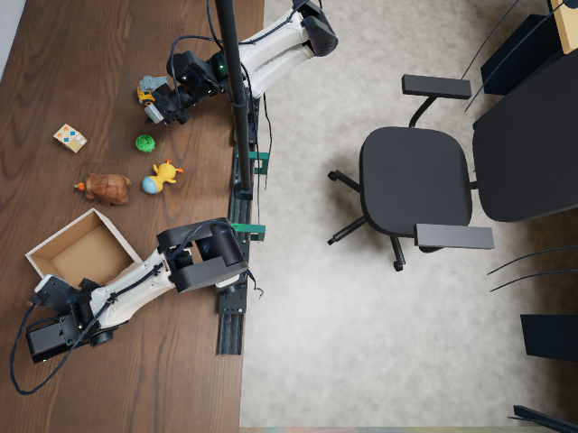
The picture puts the yellow duck toy located at (164, 169) at a depth of 0.95m.
The depth of the brown plush capybara located at (115, 185) is 0.90m.
The spot at pixel (114, 149) appears at a camera distance of 1.00m.
In the comparison between the toy cube located at (67, 138) and the spot at pixel (343, 70), the closer to the camera is the toy cube located at (67, 138).
The extra depth of the spot at pixel (370, 71) over the spot at pixel (383, 287) is 0.37m.
Of the spot at pixel (275, 78) and the spot at pixel (480, 280), the shallower in depth is the spot at pixel (275, 78).
